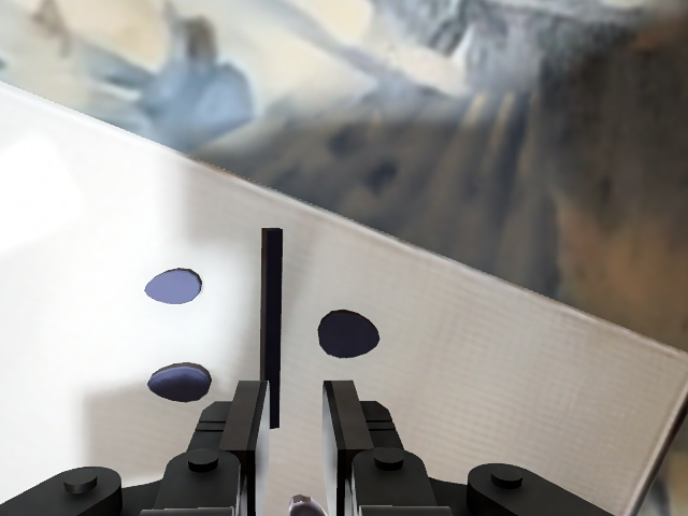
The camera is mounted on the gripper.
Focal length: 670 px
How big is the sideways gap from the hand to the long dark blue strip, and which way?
0.5 cm left

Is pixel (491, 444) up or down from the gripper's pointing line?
Down

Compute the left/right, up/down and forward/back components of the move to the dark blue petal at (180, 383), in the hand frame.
2.9 cm left / 0.4 cm up / 2.2 cm forward

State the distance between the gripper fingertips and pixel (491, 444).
6.2 cm

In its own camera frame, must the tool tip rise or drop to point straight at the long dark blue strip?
Up

